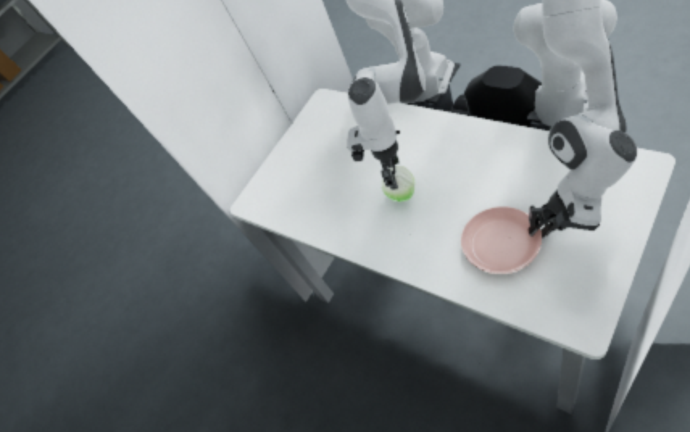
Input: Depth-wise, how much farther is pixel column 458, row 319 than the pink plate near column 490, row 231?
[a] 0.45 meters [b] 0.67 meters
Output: b
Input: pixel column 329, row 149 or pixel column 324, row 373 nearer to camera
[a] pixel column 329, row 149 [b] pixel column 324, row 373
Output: a
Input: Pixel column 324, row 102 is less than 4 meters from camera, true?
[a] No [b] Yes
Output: b
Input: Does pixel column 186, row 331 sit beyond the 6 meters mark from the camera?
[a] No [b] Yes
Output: a
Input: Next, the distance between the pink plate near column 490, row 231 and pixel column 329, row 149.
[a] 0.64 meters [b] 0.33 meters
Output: a
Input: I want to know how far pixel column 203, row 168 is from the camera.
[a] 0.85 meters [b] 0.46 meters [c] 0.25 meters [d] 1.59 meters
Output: d
